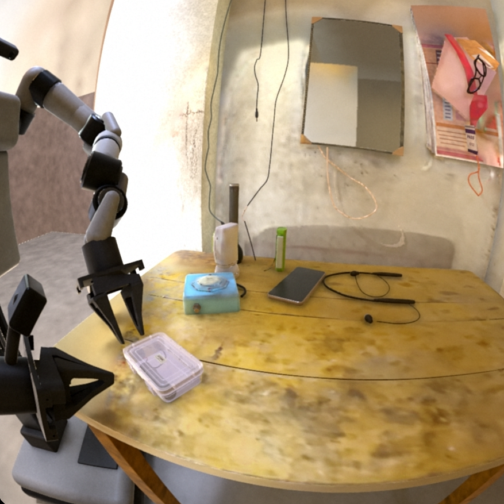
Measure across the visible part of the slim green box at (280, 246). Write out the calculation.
Actual span ≈ 9.8 cm
Opposite edges: (275, 266), (286, 229)
Apparent span = √((286 - 275)² + (266 - 229)²) = 39 px
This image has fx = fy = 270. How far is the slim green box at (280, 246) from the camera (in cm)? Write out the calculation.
Distance from the camera = focal length × actual span / apparent span = 270 × 9.8 / 39 = 67.8 cm
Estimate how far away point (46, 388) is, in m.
0.128
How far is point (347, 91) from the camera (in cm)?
72.5
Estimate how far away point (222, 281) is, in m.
0.495
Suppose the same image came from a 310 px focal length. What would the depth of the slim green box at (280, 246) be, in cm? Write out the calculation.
Distance from the camera = focal length × actual span / apparent span = 310 × 9.8 / 39 = 77.9 cm
